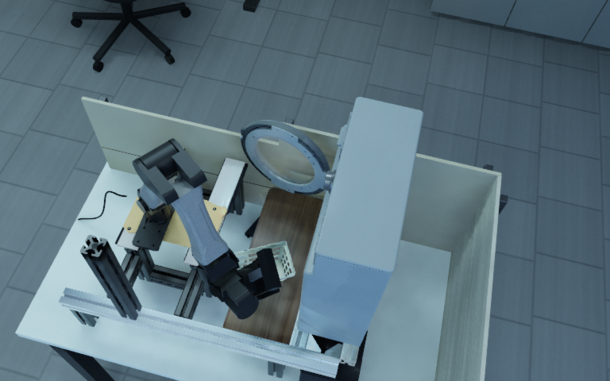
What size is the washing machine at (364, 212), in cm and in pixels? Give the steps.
True size ≈ 55.9 cm
Edge pixels: (330, 338), (394, 104)
Size in the image = √((394 − 330)² + (338 − 104)²) = 243 px
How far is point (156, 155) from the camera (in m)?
1.10
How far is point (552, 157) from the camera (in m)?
2.87
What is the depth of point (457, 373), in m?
1.30
